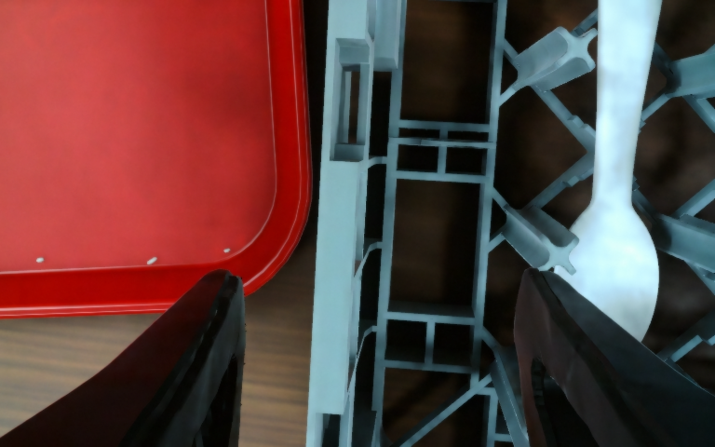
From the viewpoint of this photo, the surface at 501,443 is 293 mm away.
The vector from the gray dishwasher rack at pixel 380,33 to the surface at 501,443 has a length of 171 mm.
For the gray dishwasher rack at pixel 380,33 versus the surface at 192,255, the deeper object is the surface at 192,255.
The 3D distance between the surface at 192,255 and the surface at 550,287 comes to 211 mm.
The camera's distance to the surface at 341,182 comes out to 183 mm.
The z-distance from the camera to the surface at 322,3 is 278 mm.
